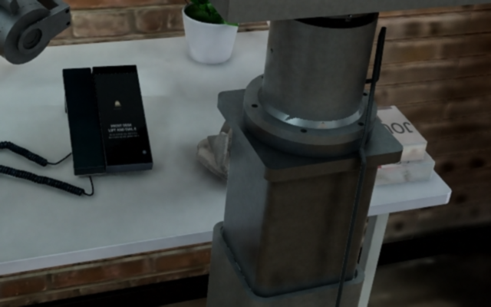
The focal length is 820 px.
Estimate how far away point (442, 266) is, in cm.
231.9
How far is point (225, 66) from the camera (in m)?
1.591
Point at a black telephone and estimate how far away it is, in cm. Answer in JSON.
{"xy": [84, 150], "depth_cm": 124.4}
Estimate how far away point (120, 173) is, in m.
1.269
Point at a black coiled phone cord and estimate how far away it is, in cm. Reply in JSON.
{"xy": [21, 173], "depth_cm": 122.8}
